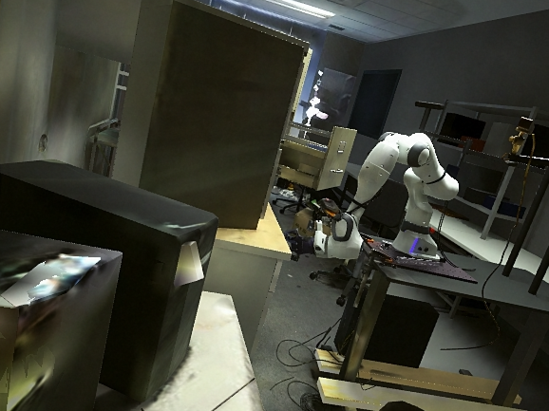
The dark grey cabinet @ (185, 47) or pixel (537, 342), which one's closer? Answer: the dark grey cabinet @ (185, 47)
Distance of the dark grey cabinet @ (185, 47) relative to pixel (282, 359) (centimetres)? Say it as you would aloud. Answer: one hundred seventy-nine centimetres
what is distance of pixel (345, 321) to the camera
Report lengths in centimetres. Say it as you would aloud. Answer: two hundred thirty-one centimetres
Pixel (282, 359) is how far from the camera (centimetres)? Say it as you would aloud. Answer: two hundred thirty-five centimetres
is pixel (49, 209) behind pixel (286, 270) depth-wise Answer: no
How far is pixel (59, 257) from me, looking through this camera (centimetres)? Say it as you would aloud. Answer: sixty-three centimetres
